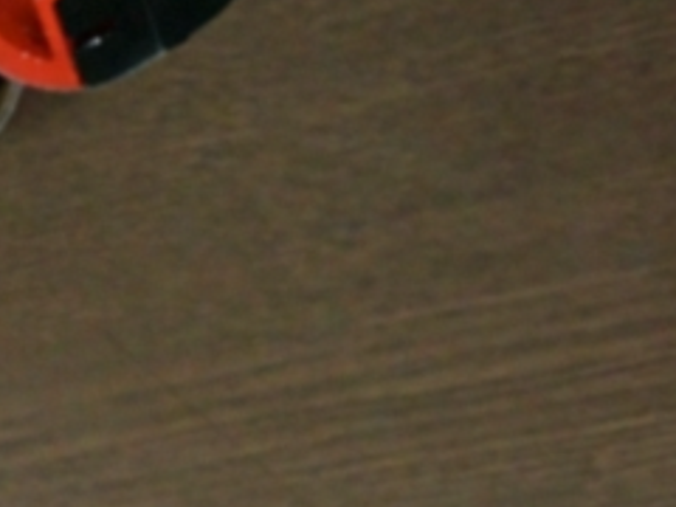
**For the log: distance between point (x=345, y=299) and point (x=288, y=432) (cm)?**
about 3.9 cm

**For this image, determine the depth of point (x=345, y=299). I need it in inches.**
about 14.1 in

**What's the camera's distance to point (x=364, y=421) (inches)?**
about 15.0 in

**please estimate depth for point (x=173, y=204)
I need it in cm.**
about 33.9 cm

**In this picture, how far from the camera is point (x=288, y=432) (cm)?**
about 38.3 cm

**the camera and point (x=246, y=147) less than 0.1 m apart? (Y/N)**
N

